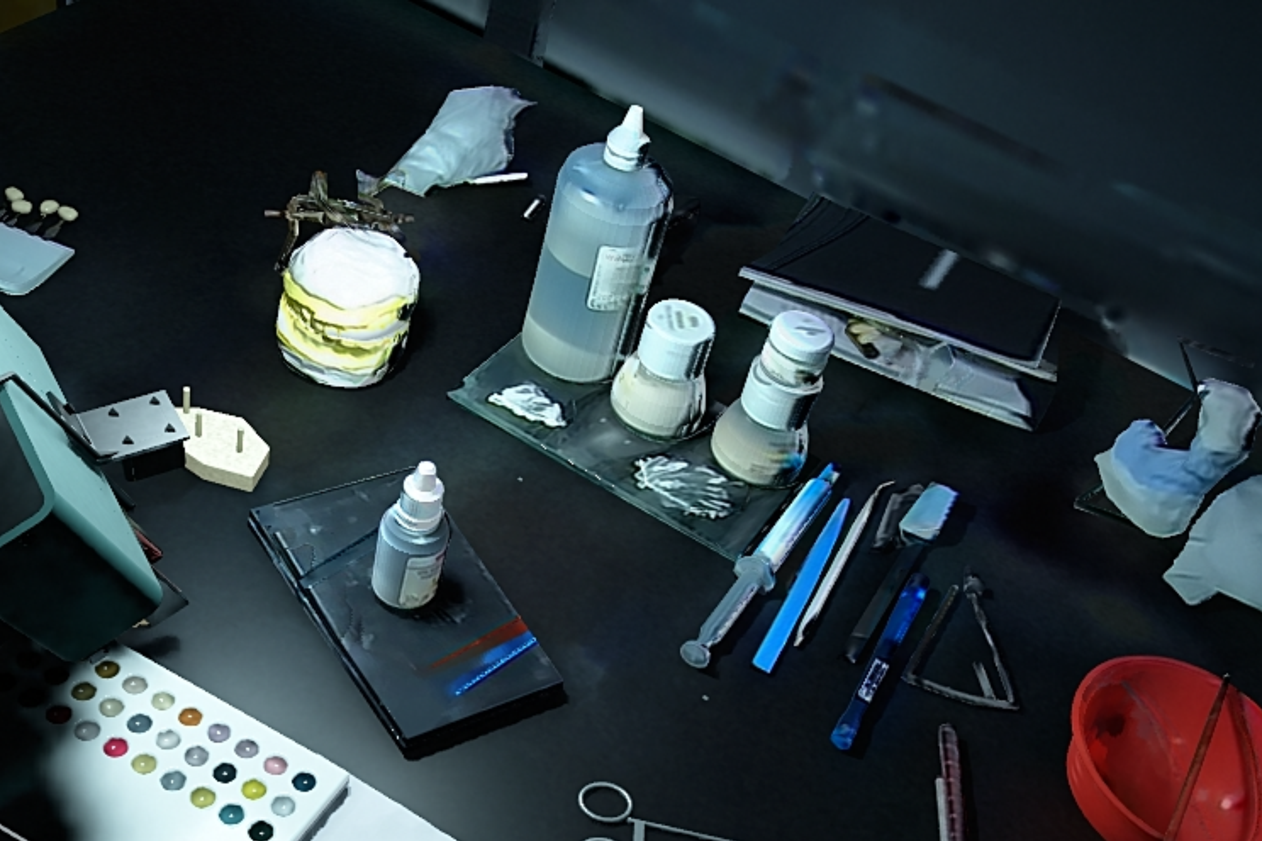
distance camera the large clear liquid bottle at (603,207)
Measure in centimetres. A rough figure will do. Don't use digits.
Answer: Seventy-four centimetres.
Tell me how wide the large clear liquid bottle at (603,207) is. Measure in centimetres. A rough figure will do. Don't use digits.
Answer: Six centimetres.
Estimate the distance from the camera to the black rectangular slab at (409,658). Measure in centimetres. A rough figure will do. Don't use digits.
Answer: Sixty-five centimetres.
